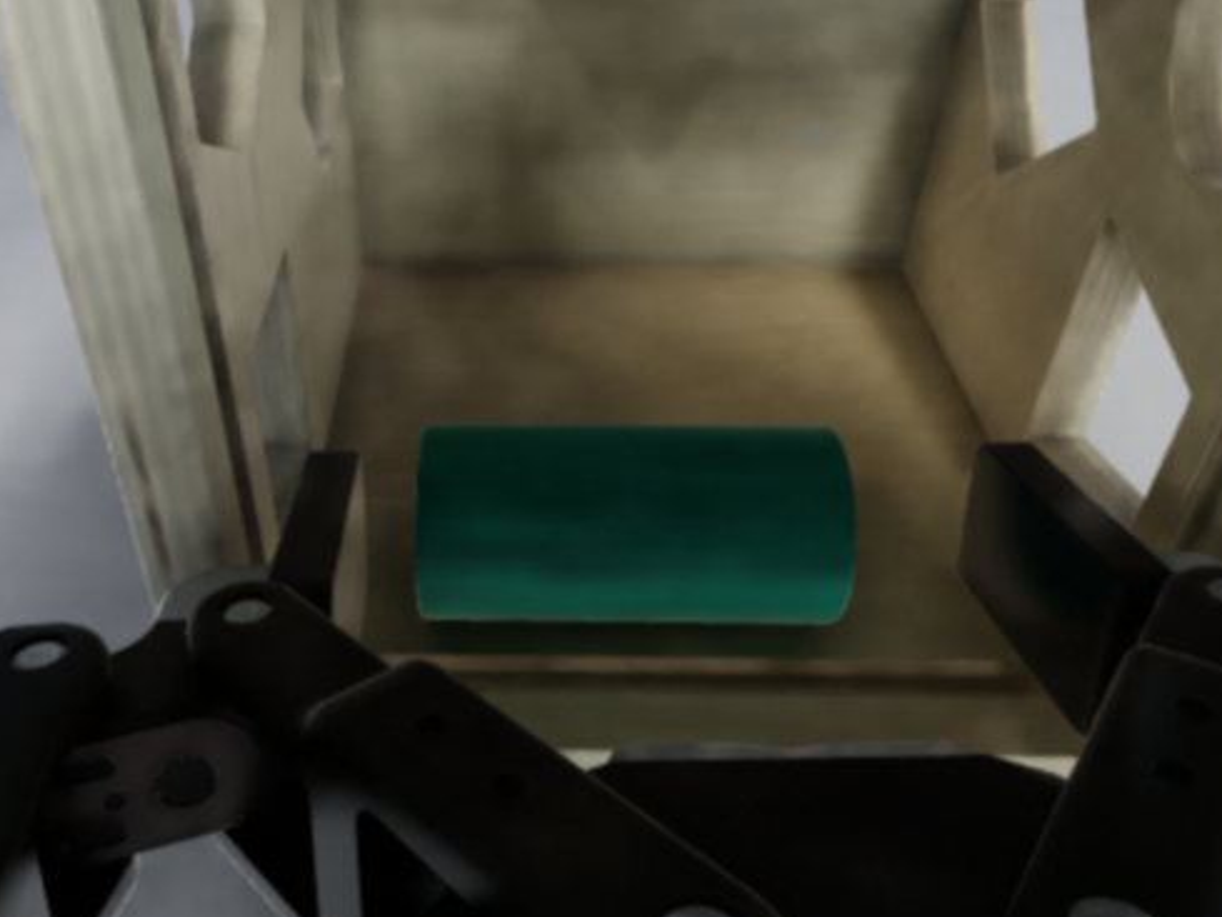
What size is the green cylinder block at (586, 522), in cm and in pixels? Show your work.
True size ≈ 6.0 cm
Edge pixels: (415, 521), (856, 525)
Size in the image = √((856 − 415)² + (525 − 521)²) = 441 px
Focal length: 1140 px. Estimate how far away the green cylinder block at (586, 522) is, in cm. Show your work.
Depth = focal length × true size ÷ size in the image = 1140 × 6.0 ÷ 441 = 15.5 cm
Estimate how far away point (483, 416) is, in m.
0.213
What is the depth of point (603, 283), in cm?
24.9
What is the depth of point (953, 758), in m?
0.095
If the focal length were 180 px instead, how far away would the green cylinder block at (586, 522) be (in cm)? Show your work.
Depth = focal length × true size ÷ size in the image = 180 × 6.0 ÷ 441 = 2.4 cm
